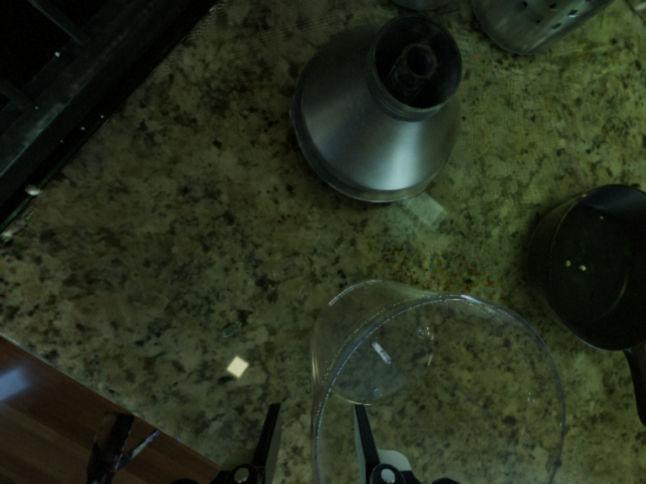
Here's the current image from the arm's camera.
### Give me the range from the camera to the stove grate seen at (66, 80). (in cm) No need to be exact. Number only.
16

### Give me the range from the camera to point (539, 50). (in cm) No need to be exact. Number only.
23

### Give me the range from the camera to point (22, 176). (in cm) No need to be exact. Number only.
17

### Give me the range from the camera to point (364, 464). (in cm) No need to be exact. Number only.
9

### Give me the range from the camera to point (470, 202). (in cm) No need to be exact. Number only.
23

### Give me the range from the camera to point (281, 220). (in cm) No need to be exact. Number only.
20

